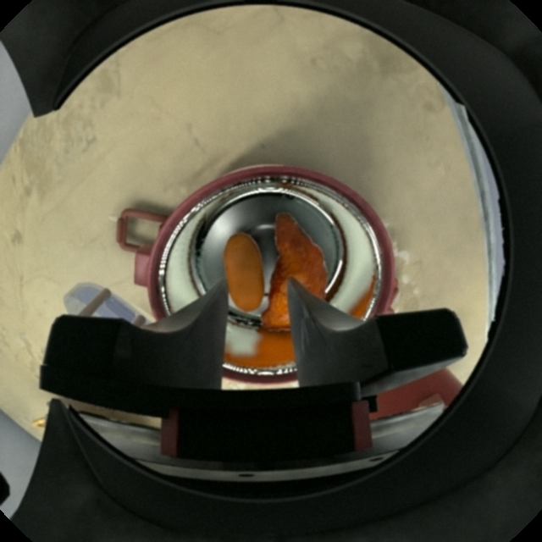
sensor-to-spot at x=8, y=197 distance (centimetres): 14
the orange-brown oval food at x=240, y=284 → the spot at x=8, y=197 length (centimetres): 25
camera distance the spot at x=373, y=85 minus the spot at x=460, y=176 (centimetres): -3
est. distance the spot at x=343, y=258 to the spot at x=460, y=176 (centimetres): 14
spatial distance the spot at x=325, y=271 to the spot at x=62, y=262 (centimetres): 23
